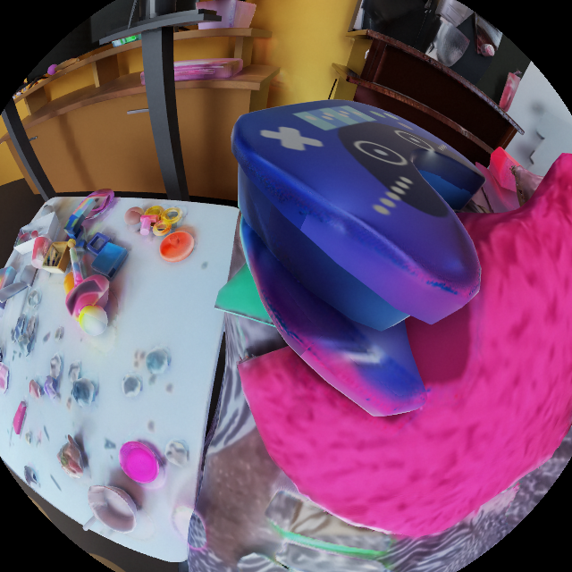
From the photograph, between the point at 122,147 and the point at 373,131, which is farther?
the point at 122,147

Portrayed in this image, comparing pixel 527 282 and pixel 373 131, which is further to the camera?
pixel 373 131

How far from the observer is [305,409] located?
0.431 feet

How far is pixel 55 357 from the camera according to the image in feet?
0.633

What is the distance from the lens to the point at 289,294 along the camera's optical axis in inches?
4.76

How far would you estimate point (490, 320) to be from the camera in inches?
3.32

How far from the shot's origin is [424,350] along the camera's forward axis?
4.18 inches

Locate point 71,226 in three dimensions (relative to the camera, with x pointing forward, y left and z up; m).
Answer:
(0.257, 0.363, 0.100)

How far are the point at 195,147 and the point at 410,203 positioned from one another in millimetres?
757

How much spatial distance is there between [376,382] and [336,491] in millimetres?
103

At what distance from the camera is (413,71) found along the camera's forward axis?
34.6cm

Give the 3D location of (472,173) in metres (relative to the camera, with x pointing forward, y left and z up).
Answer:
(0.145, -0.172, 0.104)

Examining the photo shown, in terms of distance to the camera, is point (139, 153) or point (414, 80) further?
point (139, 153)

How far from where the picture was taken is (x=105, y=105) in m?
0.418

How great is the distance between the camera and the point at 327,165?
0.100 m

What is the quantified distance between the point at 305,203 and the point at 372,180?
3.9cm

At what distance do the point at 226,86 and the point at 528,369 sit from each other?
0.704 metres
